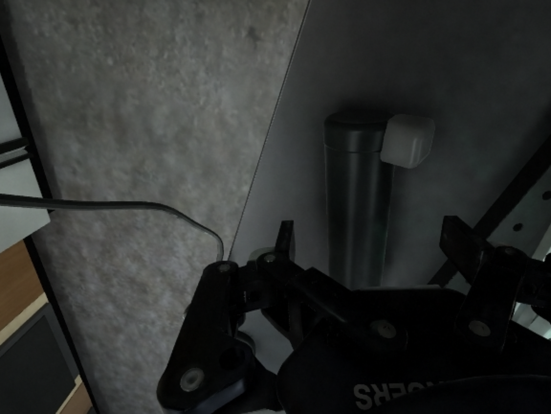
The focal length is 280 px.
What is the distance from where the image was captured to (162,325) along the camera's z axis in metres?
1.75

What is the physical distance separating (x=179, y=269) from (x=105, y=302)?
1.821ft

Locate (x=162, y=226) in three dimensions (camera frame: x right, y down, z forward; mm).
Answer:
(-510, 92, 1356)

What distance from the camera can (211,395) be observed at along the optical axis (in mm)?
67

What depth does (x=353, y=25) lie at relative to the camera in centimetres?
13.9

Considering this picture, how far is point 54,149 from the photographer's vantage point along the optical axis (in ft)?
4.04

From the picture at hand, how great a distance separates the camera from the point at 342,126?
12.9cm

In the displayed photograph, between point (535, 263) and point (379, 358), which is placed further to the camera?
point (535, 263)

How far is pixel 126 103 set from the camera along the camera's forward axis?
3.547ft

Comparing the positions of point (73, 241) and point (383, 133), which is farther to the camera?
point (73, 241)

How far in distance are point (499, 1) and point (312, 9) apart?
93 millimetres

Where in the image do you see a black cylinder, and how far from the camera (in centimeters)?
(362,178), 13.7 centimeters

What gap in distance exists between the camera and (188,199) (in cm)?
125.7

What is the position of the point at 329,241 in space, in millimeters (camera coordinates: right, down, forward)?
(36, 23, 176)

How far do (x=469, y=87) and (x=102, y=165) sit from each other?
1.36 metres

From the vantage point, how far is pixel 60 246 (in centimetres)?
151.5

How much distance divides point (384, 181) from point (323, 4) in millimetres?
95

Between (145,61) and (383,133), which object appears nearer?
(383,133)
